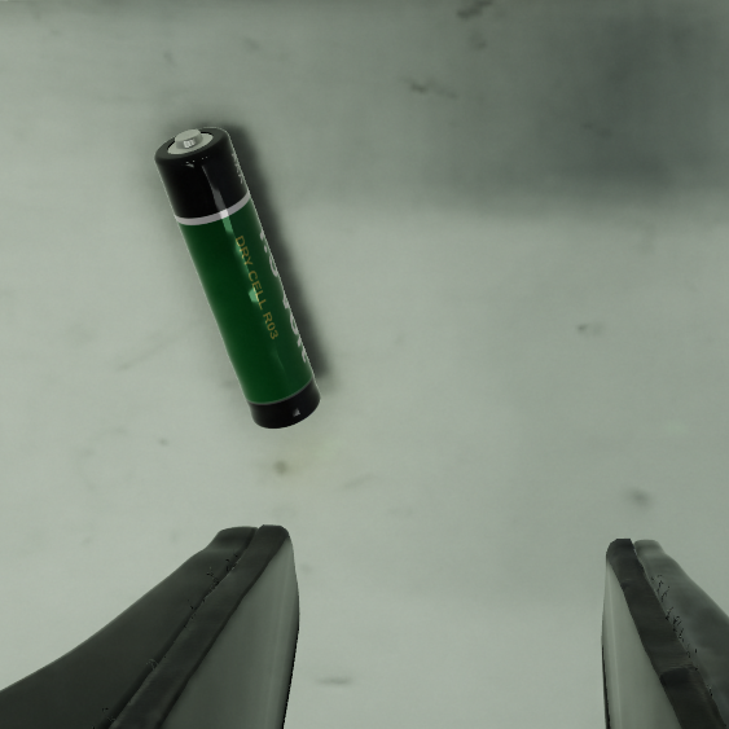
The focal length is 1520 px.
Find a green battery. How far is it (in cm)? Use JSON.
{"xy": [207, 233], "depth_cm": 19.8}
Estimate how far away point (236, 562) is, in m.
0.133
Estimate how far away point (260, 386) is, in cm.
20.9
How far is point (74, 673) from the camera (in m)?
0.102
